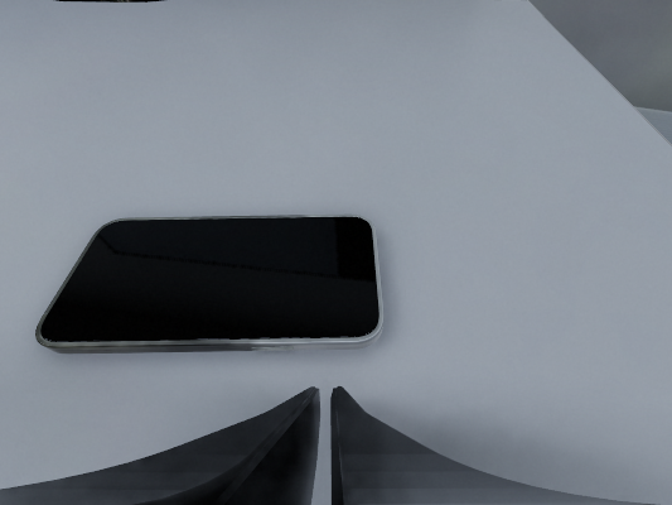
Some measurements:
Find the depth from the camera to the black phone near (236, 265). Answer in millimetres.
159 mm
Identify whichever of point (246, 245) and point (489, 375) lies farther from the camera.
point (246, 245)
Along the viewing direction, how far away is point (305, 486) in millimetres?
69 mm
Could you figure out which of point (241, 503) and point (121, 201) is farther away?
point (121, 201)
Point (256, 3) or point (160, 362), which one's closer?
point (160, 362)
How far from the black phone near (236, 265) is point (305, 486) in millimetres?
109 mm
